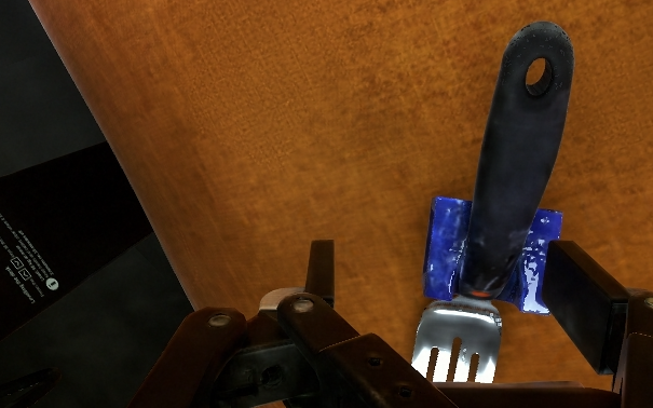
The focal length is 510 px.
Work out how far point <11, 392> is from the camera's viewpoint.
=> From the lens, point <11, 392> is about 23.6cm away.
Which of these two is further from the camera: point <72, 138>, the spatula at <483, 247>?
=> In this photo, of point <72, 138> and the spatula at <483, 247>, the more distant one is point <72, 138>.
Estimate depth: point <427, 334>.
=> Relative to the camera, point <427, 334> sits at a depth of 26.2cm.
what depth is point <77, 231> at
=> Point <77, 231> sits 33.3cm from the camera.
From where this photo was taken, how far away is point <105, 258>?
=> In camera coordinates, point <105, 258> has a depth of 34.2cm.
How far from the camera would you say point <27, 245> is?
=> Point <27, 245> is at a depth of 29.8cm.
